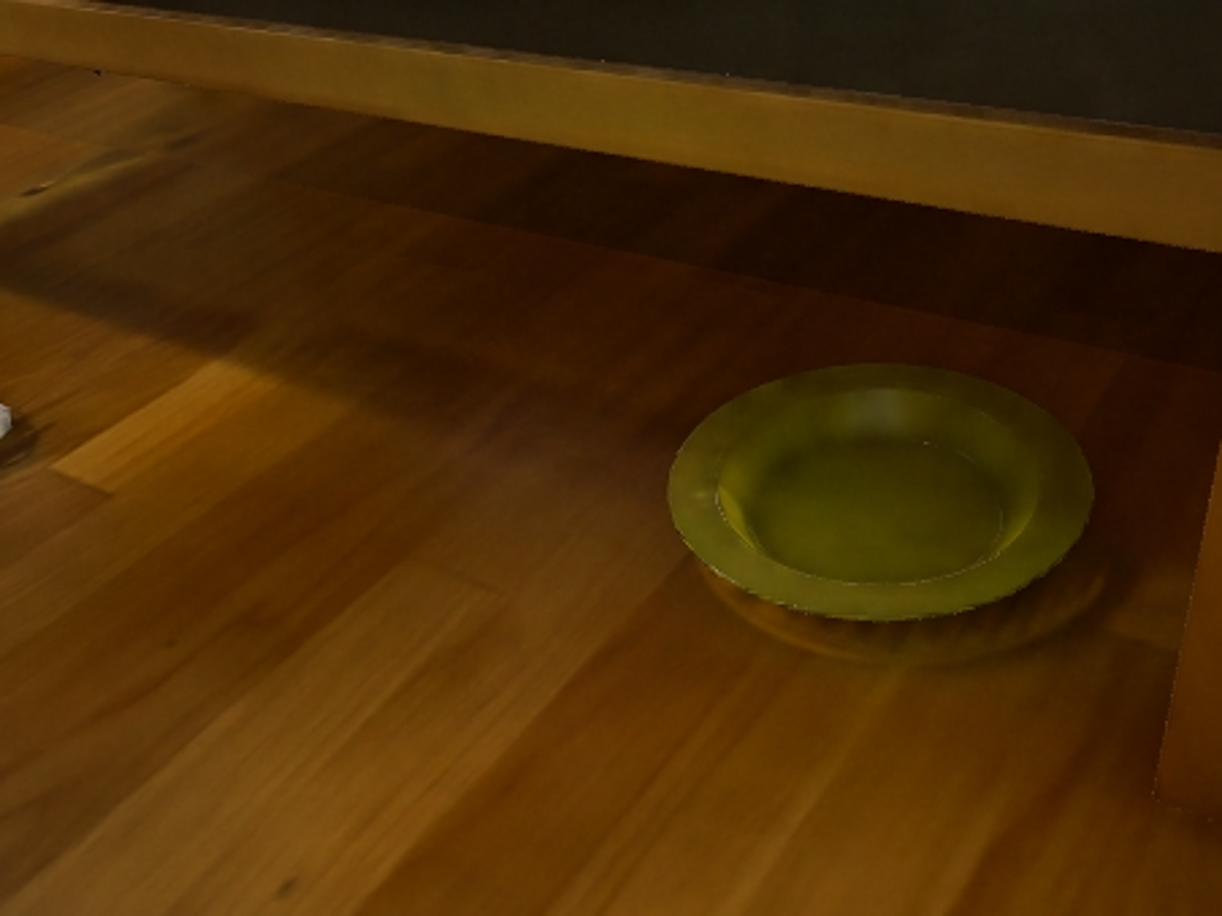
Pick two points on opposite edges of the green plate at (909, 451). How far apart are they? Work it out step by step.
Actual size ≈ 17.8 cm
Edge pixels: (667, 491), (1094, 491)
Apparent size = 1094 - 667 = 427 px
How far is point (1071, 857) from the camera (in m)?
0.421
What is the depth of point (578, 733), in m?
0.485
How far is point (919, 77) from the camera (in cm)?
33.5
